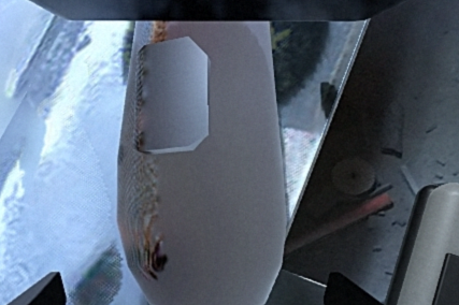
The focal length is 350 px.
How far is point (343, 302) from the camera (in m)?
0.105
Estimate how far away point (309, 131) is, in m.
0.174
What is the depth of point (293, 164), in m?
0.172
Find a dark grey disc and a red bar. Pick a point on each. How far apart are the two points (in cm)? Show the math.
Dark grey disc: pixel (344, 170), depth ≈ 87.8 cm
Red bar: pixel (354, 217), depth ≈ 83.7 cm
Difference in the image plane ≈ 11.3 cm
Depth difference = 87.8 − 83.7 = 4.1 cm
Distance = √(difference in the image plane² + depth difference²) = √(11.3² + 4.1²) = 12.0 cm
